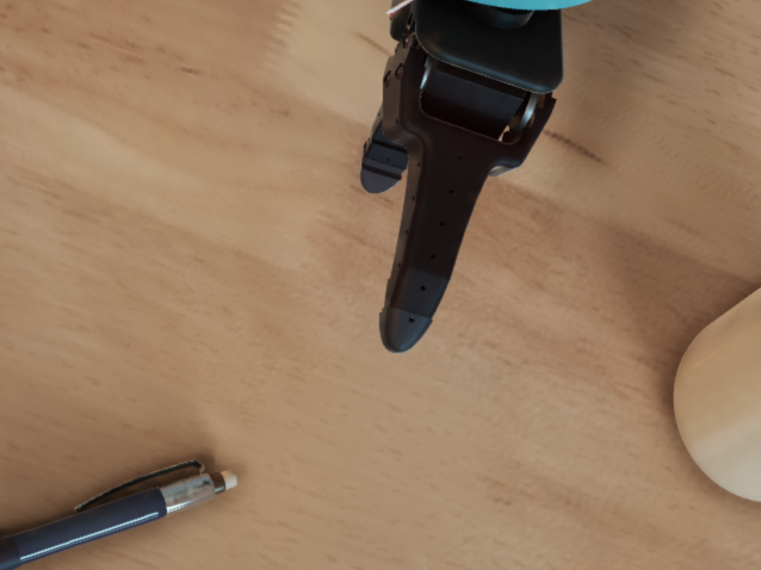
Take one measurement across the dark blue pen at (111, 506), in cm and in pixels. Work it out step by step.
True size ~ 1.5 cm
Edge pixels: (106, 491), (121, 533)
Size in the image = sqrt((121 - 106)**2 + (533 - 491)**2) = 45 px
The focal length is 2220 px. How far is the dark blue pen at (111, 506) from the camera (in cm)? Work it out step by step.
Distance = focal length * true size / size in the image = 2220 * 1.5 / 45 = 74.0 cm
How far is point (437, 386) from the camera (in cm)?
77.7
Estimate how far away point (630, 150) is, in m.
0.830
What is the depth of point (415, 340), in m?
0.656
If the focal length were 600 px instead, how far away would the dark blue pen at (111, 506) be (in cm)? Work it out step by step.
Distance = focal length * true size / size in the image = 600 * 1.5 / 45 = 20.0 cm
